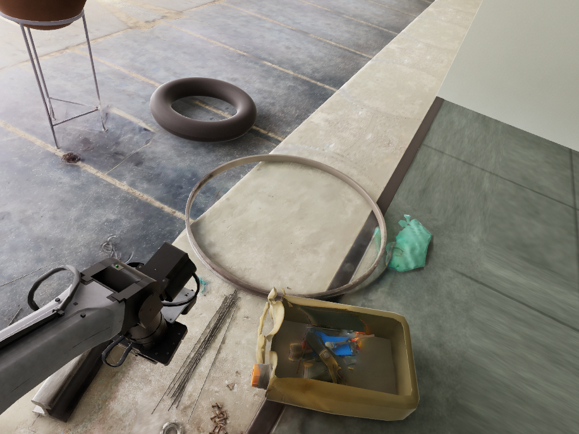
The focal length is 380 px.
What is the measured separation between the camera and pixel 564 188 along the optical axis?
151.6cm

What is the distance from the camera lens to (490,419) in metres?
0.810

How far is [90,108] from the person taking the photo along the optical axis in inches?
60.75

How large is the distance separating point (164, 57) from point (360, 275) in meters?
1.580

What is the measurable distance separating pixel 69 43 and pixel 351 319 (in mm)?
1931

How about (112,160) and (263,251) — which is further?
(112,160)

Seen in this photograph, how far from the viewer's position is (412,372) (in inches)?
29.38

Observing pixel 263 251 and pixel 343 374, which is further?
pixel 263 251

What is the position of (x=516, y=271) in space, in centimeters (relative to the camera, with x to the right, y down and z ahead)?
(66.9, 16.1, 113.9)

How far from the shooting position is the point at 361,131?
1.558m

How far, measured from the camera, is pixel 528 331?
991 millimetres

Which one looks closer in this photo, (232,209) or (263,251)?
(263,251)

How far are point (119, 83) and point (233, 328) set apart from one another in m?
1.359

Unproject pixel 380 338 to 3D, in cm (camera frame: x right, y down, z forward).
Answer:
(20.8, 27.9, 88.0)

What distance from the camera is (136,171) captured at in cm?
133.5

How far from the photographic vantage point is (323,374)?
79.8 centimetres

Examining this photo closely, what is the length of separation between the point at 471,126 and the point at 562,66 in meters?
0.402
